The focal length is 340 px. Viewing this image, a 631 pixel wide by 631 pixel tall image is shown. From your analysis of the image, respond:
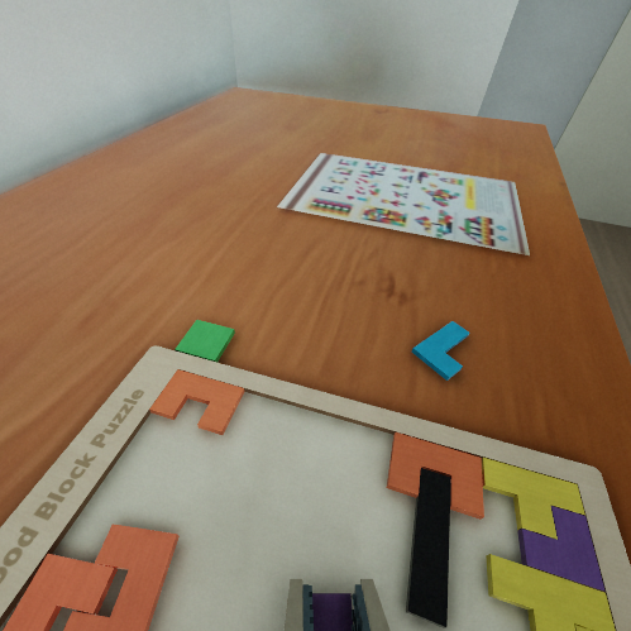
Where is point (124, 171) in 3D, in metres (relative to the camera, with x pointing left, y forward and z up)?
(0.240, 0.419, 0.180)

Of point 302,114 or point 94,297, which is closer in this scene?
point 94,297

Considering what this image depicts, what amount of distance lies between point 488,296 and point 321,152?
0.33m

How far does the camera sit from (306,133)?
0.55m

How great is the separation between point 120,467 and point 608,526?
0.773ft

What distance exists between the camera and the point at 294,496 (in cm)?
15.9

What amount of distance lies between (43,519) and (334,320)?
0.646 feet

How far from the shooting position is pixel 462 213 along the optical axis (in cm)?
37.6

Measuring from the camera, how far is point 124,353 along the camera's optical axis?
0.720 ft

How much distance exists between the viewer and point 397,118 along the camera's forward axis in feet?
2.04

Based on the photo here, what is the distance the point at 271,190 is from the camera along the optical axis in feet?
1.31

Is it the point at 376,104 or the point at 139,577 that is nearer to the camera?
the point at 139,577

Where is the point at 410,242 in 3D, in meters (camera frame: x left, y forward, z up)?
(-0.092, 0.336, 0.070)

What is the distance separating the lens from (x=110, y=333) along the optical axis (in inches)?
9.11

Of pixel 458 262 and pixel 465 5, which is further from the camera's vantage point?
pixel 465 5

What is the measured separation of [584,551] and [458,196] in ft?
1.16

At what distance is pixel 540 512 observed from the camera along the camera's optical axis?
0.521 feet
